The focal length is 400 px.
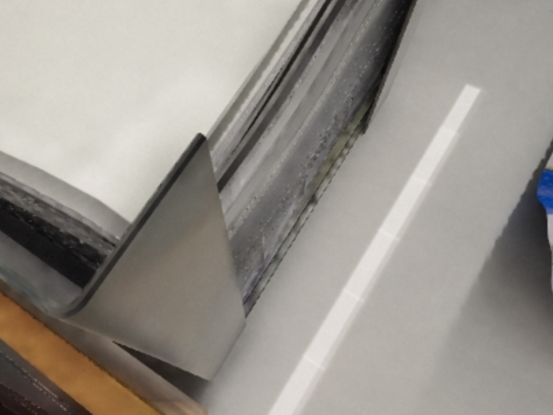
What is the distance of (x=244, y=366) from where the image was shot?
0.441 ft

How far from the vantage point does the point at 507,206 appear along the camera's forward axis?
16.5 centimetres

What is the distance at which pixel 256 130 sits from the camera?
0.08m

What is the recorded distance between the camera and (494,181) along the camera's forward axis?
0.557ft

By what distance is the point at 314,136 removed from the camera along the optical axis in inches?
4.11

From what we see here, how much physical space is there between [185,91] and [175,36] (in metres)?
0.01

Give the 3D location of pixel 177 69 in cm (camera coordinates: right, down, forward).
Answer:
(-1.5, -1.9, 5.5)

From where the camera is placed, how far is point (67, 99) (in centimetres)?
5.1

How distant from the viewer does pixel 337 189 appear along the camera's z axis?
0.17 metres

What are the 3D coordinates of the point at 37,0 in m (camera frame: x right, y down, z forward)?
(-0.038, -0.033, 0.057)

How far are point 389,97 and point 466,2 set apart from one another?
68 millimetres

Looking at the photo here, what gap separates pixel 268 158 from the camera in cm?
8.3

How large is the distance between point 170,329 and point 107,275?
29mm

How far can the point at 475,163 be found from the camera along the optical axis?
0.568 ft

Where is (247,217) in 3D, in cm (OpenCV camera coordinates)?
(-0.8, 0.2, 8.7)

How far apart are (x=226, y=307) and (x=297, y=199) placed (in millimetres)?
62
